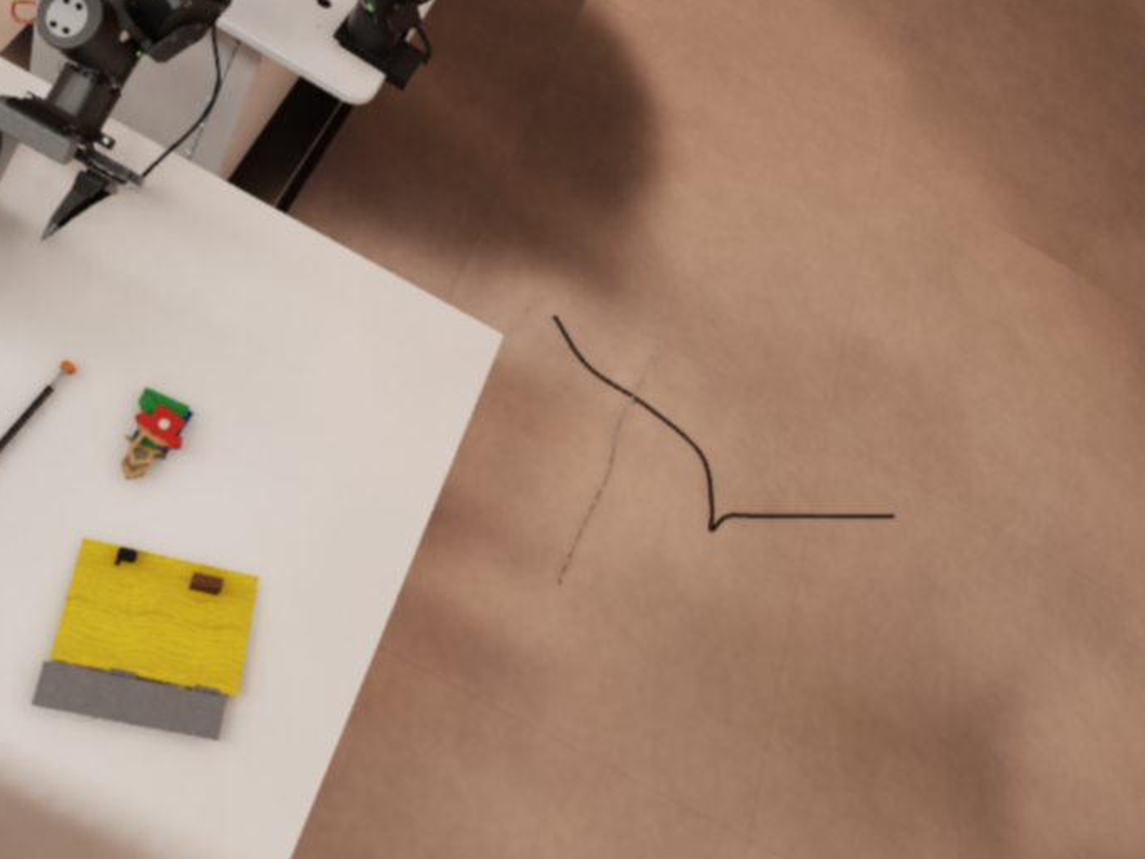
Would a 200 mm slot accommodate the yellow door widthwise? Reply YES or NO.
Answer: YES
